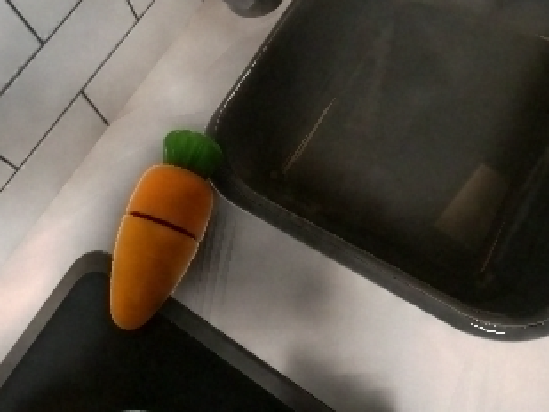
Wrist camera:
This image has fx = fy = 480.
The estimated depth of the carrot near (151, 249) from the camera is 19.5 cm.
The estimated depth of pixel (125, 0) from the camera is 21.9 cm.
The estimated depth of pixel (416, 313) from the camera is 21.4 cm.
